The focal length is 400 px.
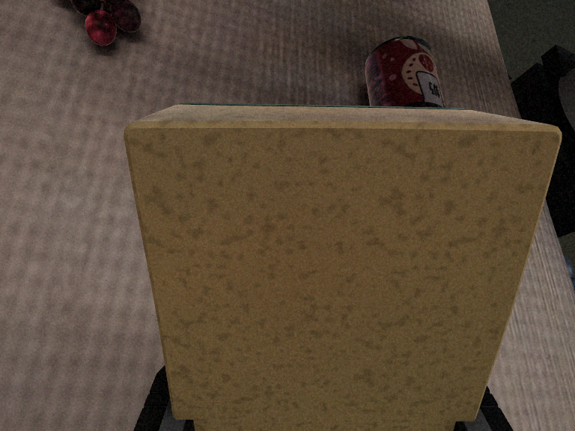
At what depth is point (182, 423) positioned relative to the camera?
0.275 ft

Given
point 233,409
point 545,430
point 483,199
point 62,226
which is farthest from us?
point 545,430

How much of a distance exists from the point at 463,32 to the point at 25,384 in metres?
0.47

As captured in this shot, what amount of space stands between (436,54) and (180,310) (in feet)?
1.26

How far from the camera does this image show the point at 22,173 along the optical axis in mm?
197

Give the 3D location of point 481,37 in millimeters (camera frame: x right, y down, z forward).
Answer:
(207, -191, 425)

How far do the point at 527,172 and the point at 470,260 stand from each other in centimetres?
1.7

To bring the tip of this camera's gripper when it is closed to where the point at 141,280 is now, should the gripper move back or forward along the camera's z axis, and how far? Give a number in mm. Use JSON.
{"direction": "forward", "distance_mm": 86}

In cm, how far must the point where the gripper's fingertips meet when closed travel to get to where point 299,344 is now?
4.1

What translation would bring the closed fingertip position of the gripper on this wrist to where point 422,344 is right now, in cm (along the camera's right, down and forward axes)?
(1.8, -1.9, -3.6)

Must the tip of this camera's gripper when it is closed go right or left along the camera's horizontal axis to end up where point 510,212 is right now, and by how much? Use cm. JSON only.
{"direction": "right", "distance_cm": 2.8}

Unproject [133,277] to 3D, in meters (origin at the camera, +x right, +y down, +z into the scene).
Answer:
(-0.076, 0.031, 0.197)

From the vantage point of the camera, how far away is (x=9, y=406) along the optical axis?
160 millimetres

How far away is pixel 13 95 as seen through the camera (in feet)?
0.69

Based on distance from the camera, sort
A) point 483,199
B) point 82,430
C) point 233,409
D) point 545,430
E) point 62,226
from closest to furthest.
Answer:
point 483,199 < point 233,409 < point 82,430 < point 62,226 < point 545,430

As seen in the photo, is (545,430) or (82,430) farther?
(545,430)

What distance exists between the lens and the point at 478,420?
0.277 ft

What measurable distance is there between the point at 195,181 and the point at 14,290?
0.16 metres

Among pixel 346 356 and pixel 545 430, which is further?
pixel 545 430

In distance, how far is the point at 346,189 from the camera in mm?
63

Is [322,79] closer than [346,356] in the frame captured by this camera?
No

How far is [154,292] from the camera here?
0.07 meters

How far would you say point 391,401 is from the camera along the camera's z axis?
0.269 ft

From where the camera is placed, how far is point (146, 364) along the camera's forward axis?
0.18m

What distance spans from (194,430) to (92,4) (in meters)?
0.24

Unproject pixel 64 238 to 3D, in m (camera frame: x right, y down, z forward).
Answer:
(-0.108, 0.011, 0.193)

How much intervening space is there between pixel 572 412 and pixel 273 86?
0.30 m
